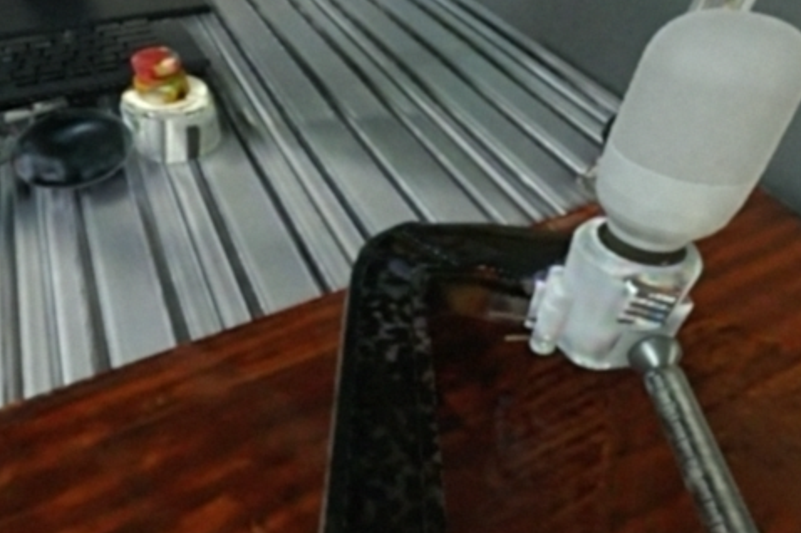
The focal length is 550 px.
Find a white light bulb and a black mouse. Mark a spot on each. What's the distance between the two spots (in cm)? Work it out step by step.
White light bulb: pixel (681, 151), depth ≈ 16.1 cm
Black mouse: pixel (99, 134), depth ≈ 33.9 cm
Difference in the image plane ≈ 26.9 cm
Depth difference = 33.9 - 16.1 = 17.8 cm
Total distance = sqrt(difference in the image plane^2 + depth difference^2) = sqrt(26.9^2 + 17.8^2) = 32.3 cm
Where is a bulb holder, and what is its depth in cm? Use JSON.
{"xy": [590, 299], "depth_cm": 20.8}
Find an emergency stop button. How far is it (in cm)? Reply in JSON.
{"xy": [168, 103], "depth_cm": 36.0}
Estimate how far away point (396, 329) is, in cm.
22.1
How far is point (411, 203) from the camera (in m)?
0.372
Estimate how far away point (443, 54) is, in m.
0.497
